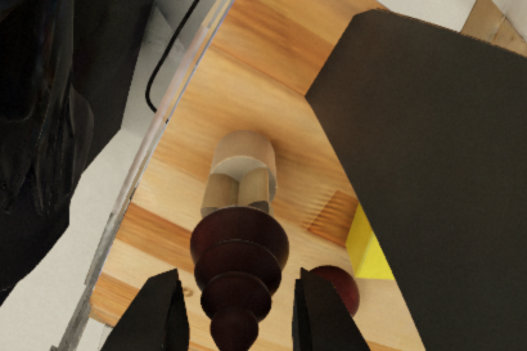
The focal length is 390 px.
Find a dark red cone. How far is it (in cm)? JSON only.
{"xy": [241, 255], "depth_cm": 11.0}
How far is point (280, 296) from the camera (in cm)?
22.6
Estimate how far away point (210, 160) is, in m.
0.19
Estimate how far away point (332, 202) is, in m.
0.20
